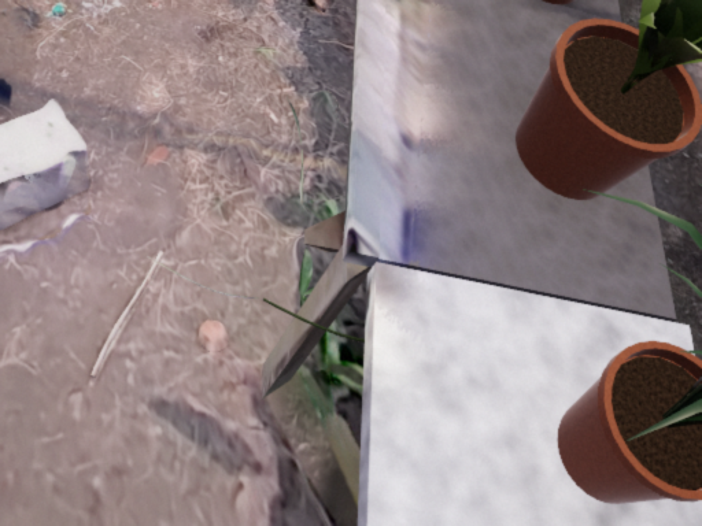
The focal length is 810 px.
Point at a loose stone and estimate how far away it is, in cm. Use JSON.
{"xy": [217, 336], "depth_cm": 123.0}
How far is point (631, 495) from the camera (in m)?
0.77
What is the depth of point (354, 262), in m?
0.90
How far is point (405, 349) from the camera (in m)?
0.83
